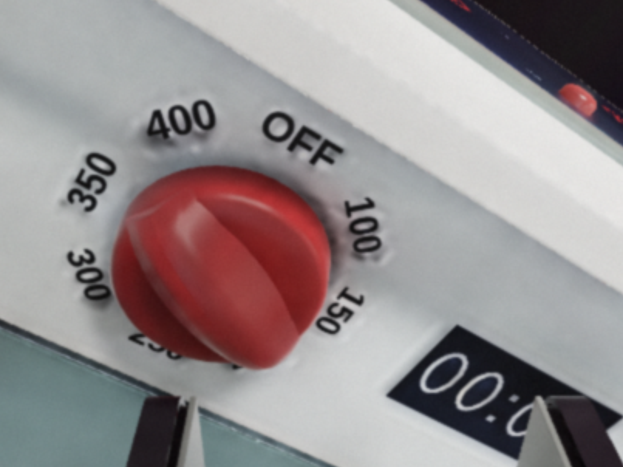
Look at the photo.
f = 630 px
Quick one: depth of the red stove knob near (226,302) in mm? Format: JSON
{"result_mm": 101}
Quick one: depth of pixel (61,33) in mm? Format: JSON
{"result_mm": 96}
Quick one: depth of pixel (589,177) in mm? Format: JSON
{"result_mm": 111}
Pixel (61,33) — how much sideways and how much up or down to line up in mm? Format: JSON Count right and down as positive.
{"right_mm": -46, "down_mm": -60}
